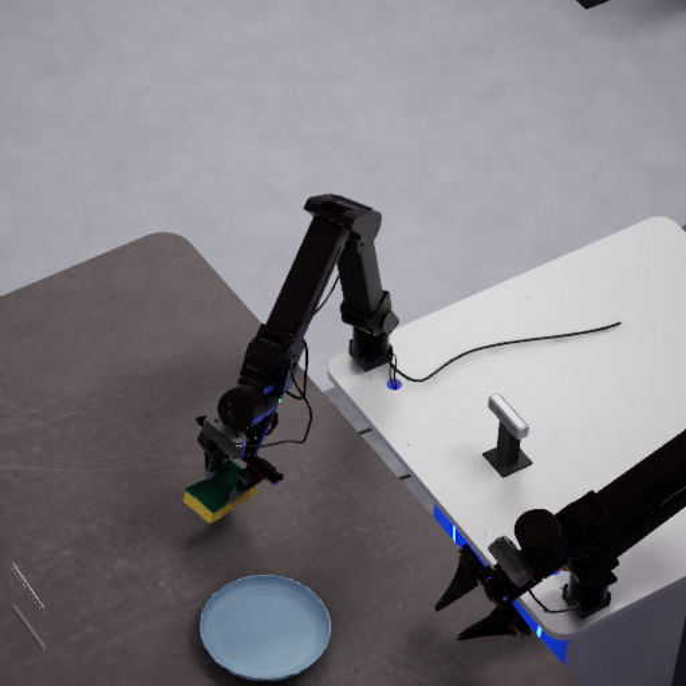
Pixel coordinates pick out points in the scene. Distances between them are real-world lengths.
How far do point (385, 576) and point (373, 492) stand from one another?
6.79 inches

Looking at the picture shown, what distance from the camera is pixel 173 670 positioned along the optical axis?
3.999m

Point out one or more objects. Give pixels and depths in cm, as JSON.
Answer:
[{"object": "blue plate", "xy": [268, 612], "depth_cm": 407.6}]

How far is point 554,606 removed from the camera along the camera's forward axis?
13.519 feet

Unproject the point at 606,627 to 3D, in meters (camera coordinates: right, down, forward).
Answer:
(0.435, 0.471, 4.430)

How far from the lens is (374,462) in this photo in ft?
14.116

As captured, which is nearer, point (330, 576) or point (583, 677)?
point (330, 576)

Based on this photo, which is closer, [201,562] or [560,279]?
[201,562]

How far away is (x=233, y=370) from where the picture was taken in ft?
14.541

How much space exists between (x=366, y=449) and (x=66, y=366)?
1.713ft

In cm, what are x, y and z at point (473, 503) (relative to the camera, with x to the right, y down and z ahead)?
(20.8, 25.5, 426.2)

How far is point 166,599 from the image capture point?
4092 mm

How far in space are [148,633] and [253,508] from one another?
0.295m

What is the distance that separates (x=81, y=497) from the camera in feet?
13.868

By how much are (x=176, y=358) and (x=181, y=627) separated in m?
0.564

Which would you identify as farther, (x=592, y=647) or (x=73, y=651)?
(x=592, y=647)

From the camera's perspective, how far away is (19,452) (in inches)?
168.83

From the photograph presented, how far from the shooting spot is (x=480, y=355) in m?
4.489
